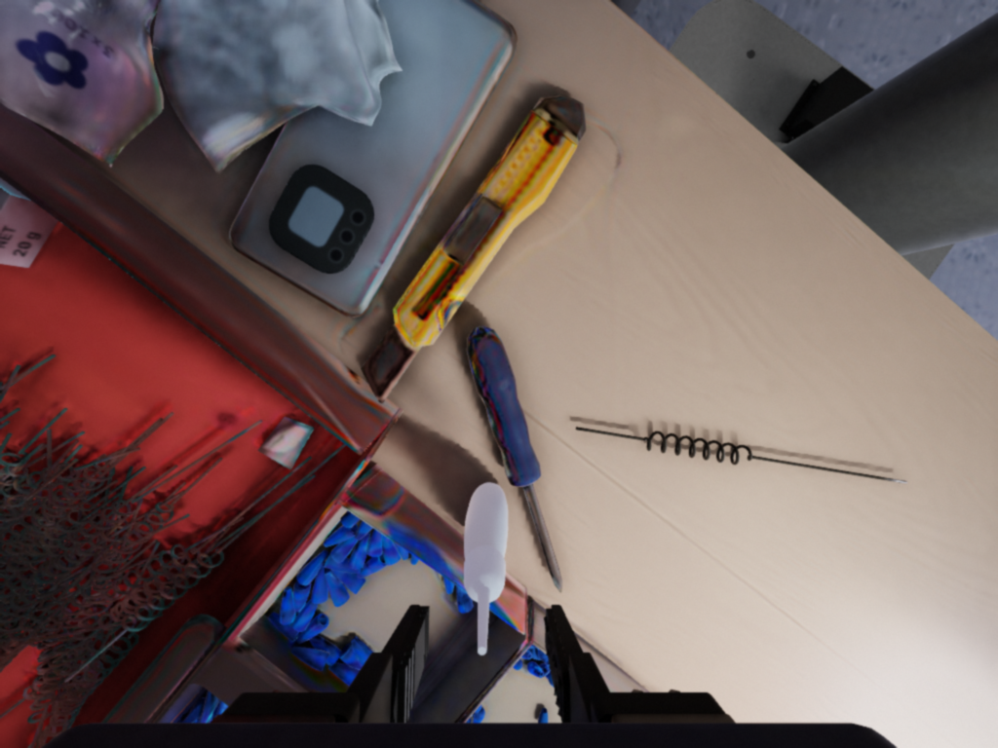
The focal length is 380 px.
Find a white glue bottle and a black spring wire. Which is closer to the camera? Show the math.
White glue bottle: pixel (492, 522), depth: about 17.8 cm
Black spring wire: pixel (691, 448), depth: about 21.3 cm
Comparison: 17.8 < 21.3
Answer: white glue bottle
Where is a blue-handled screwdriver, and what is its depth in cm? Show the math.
Location: (515, 441)
Edges: (477, 327), (562, 582)
Size in the image = sqrt((562 - 477)^2 + (582 - 327)^2) = 269 px
Real size: about 14.8 cm
Depth = focal length * real size / size in the image = 380 * 14.8 / 269 = 20.9 cm
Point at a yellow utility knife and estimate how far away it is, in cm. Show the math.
Location: (438, 302)
Edges: (373, 392), (576, 100)
Size in the image = sqrt((576 - 373)^2 + (392 - 100)^2) = 356 px
Real size: about 17.9 cm
Depth = focal length * real size / size in the image = 380 * 17.9 / 356 = 19.1 cm
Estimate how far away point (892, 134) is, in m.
0.32
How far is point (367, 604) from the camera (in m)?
0.22
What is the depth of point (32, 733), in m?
0.23
